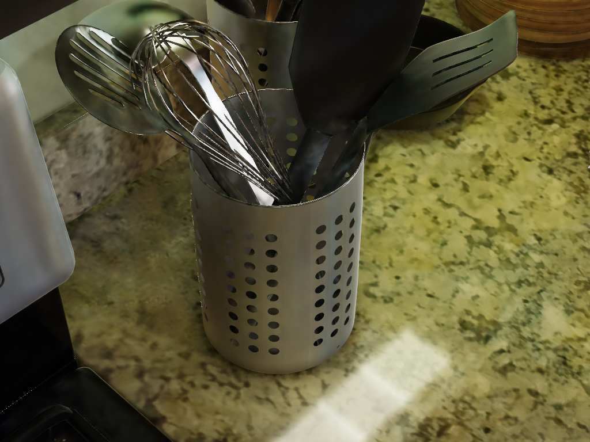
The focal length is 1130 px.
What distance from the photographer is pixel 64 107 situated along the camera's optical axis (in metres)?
0.908

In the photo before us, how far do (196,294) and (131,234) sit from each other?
0.293ft

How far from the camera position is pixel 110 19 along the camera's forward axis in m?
0.768

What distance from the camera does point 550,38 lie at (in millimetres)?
1094

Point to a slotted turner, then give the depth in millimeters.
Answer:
[419,92], 728 millimeters

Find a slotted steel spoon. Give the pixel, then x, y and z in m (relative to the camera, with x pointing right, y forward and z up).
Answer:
(151, 125), at (-0.091, 0.714, 0.061)

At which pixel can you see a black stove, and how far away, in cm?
[85, 431], 79.7 cm

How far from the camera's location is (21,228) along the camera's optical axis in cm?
69.7

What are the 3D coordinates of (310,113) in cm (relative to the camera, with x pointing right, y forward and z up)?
(1.1, 76.8, 7.4)

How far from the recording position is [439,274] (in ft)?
3.004

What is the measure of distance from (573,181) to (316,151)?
31.5 centimetres

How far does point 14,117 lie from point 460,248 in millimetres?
417

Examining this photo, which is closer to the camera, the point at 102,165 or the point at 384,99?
the point at 384,99

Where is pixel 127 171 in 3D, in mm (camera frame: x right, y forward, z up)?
(-145, 977, 43)

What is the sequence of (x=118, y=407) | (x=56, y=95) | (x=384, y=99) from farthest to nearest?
(x=56, y=95) → (x=118, y=407) → (x=384, y=99)

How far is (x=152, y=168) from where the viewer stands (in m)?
1.000

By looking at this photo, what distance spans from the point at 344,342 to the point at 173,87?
0.273m

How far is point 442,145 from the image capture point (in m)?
1.027

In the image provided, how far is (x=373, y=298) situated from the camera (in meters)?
0.897

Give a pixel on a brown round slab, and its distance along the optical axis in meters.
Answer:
(567,25), 1.087 meters

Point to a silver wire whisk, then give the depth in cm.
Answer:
(276, 153), 77.5 cm
